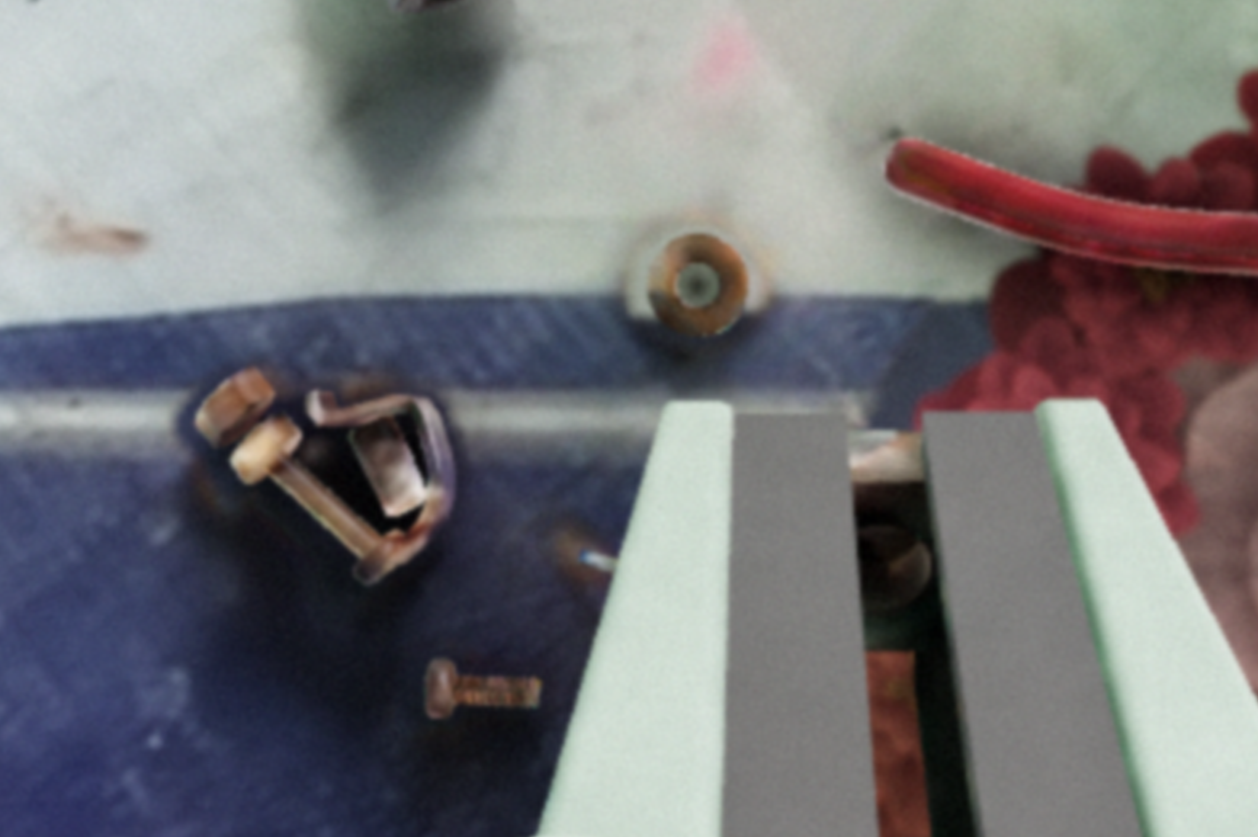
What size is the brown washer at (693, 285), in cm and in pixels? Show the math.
Physical size: about 1.5 cm
Edges: (648, 285), (750, 285)
Size in the image = 750 - 648 = 102 px
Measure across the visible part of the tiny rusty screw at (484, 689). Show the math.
Physical size: about 1.6 cm
Edges: (423, 689), (538, 689)
Size in the image = 538 - 423 = 115 px
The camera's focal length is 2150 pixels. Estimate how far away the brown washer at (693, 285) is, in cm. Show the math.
Depth = focal length * physical size / size in the image = 2150 * 1.5 / 102 = 31.6 cm
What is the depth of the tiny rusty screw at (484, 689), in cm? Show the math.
Depth = focal length * physical size / size in the image = 2150 * 1.6 / 115 = 29.9 cm
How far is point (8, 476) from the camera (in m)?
0.323
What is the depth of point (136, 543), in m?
0.319
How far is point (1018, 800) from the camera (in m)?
0.105
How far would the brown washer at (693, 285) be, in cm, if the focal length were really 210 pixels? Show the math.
Depth = focal length * physical size / size in the image = 210 * 1.5 / 102 = 3.1 cm
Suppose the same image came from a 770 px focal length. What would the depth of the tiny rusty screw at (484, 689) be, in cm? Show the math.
Depth = focal length * physical size / size in the image = 770 * 1.6 / 115 = 10.7 cm
